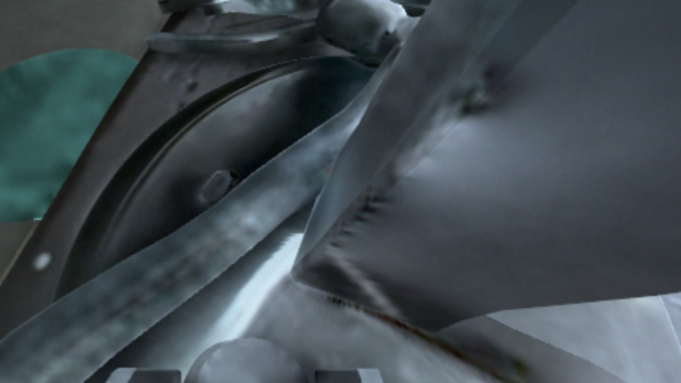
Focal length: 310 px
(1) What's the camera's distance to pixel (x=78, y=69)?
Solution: 487 mm
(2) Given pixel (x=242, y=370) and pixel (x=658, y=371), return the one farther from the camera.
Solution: Pixel (x=658, y=371)
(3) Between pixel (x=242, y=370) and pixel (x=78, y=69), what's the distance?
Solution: 690 mm
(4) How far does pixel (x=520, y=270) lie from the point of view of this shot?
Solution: 60 mm
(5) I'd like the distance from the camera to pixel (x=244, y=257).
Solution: 108 mm
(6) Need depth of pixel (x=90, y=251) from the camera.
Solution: 107 mm
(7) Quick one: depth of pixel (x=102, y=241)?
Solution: 108 mm
